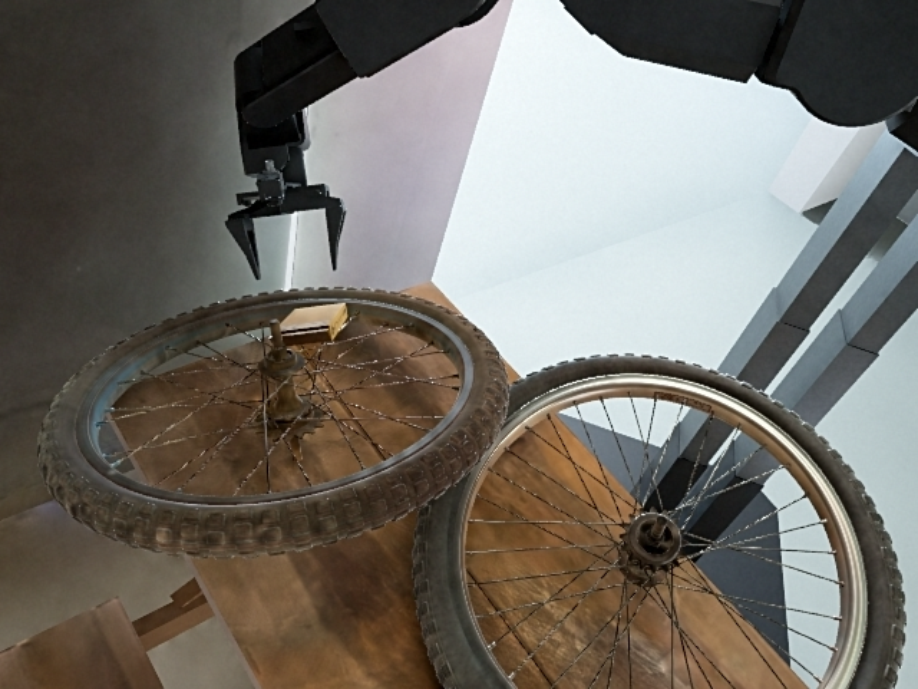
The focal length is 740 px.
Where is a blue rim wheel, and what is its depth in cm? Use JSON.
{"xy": [126, 498], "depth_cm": 63.4}
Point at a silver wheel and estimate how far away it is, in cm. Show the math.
Position in the image: (639, 561)
Edge pixels: (455, 531), (854, 531)
Size in pixels = 854 - 455 = 399 px
True size ≈ 41.9 cm
Depth = focal length · true size / size in pixels = 740 · 41.9 / 399 = 77.7 cm
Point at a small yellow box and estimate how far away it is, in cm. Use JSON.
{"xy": [310, 317], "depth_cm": 91.6}
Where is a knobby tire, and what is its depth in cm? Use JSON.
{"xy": [888, 610], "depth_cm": 71.6}
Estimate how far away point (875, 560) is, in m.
0.75
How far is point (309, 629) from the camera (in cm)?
74.0
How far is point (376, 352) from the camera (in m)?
1.02
